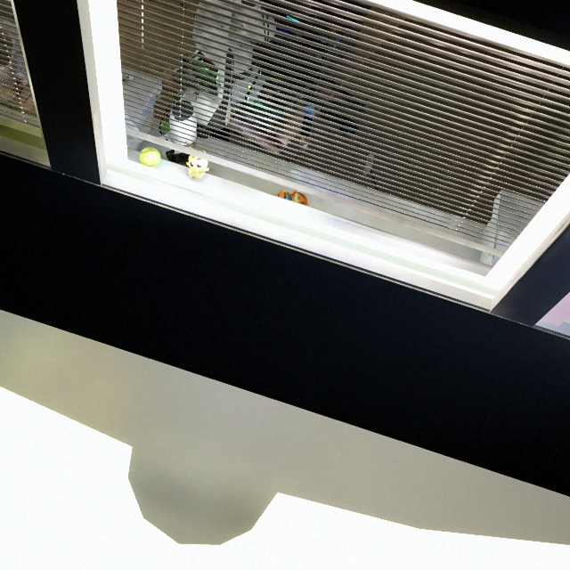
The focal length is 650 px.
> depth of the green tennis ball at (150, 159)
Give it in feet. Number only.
6.6
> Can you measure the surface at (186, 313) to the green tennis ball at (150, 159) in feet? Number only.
2.4
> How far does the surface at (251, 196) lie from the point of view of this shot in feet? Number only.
6.7
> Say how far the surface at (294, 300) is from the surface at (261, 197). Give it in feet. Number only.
1.3
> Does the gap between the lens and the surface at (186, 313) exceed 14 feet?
No.
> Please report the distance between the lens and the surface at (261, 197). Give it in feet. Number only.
6.8
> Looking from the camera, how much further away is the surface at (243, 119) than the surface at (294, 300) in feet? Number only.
1.4
